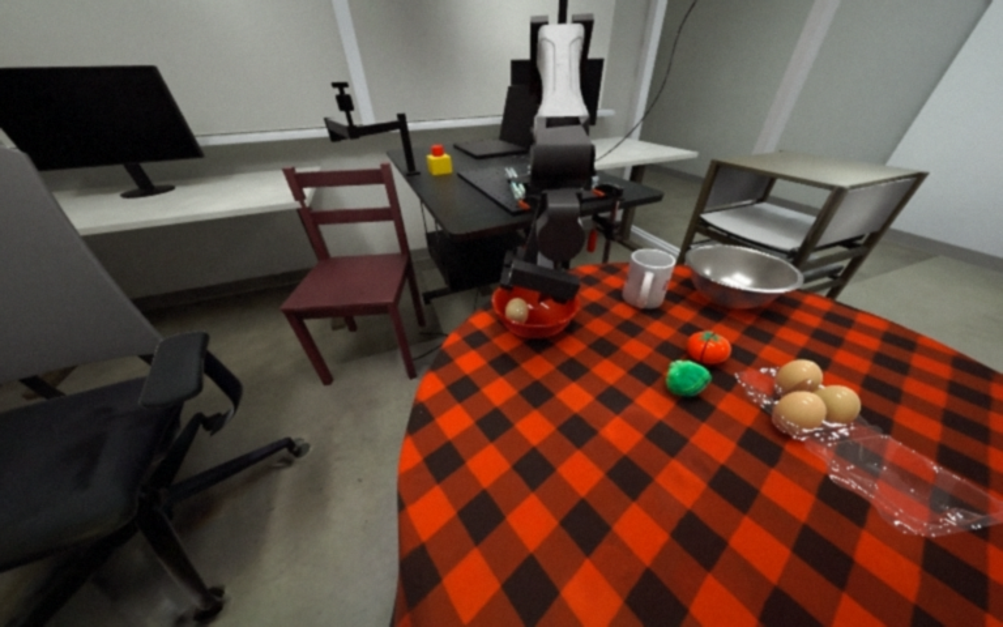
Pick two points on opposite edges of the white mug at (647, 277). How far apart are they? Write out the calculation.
True size ≈ 8.2 cm
Edges: (627, 272), (668, 284)
Size in the image = sqrt((668 - 627)^2 + (284 - 272)^2) = 43 px
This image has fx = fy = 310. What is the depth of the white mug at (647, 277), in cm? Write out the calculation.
Depth = focal length * true size / size in the image = 310 * 8.2 / 43 = 59.1 cm
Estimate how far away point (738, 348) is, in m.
0.546
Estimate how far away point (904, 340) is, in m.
0.550
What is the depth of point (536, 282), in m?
0.404
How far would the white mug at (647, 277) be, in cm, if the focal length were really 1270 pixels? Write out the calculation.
Depth = focal length * true size / size in the image = 1270 * 8.2 / 43 = 242.2 cm
